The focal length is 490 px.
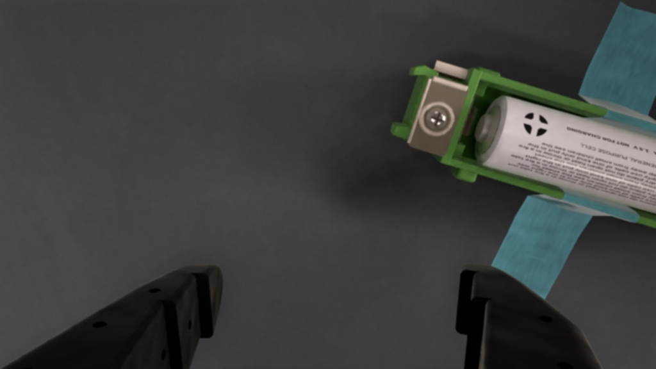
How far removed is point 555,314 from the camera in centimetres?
6.2

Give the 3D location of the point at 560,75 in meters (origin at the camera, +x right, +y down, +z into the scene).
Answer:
(0.051, -0.024, 0.107)

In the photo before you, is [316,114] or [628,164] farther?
[316,114]

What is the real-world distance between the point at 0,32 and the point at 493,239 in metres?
0.123

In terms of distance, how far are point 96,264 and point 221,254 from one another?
3.2cm

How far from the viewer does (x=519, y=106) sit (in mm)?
93

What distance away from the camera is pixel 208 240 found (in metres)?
0.119

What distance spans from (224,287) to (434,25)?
0.258 feet

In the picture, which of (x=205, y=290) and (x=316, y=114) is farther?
(x=316, y=114)

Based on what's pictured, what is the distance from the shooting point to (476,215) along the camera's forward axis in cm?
11.4

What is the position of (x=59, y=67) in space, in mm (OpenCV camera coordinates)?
(-61, -27, 112)

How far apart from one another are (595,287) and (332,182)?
0.067 m

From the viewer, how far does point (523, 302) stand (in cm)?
6.5

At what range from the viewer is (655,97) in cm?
10.7

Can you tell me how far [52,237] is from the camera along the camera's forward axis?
12.1cm

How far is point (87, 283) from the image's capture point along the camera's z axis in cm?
12.3

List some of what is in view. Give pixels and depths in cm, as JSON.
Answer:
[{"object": "white battery", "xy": [548, 156], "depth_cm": 9.2}]
